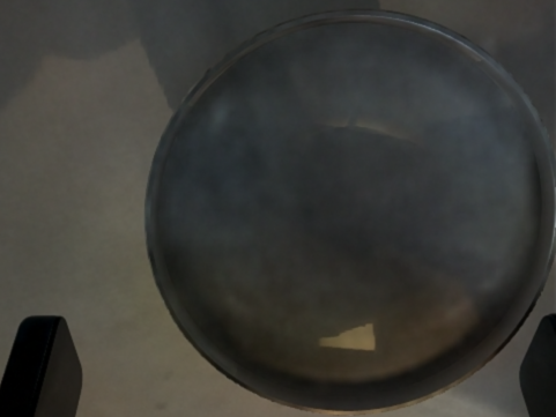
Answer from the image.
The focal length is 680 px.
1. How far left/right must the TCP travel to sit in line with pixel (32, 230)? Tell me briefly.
That's 0.087 m left.
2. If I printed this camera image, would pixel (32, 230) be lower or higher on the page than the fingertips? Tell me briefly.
In the camera image, pixel (32, 230) appears higher than the fingertips.
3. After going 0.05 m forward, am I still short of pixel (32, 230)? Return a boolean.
true
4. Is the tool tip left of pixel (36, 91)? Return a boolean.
false
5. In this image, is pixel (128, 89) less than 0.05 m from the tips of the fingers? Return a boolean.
false
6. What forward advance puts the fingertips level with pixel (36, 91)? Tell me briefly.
About 0.102 m along the axis.
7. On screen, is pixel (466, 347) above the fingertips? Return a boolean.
False.
